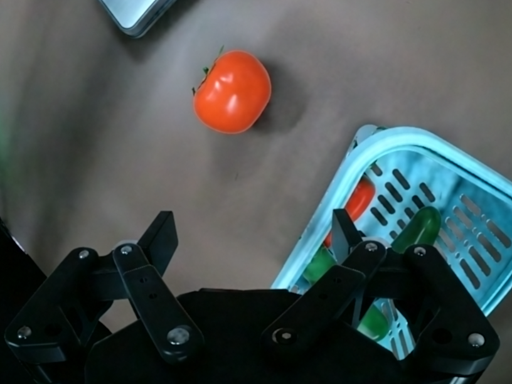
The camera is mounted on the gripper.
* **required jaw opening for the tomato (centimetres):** 6.2
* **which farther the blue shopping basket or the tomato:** blue shopping basket
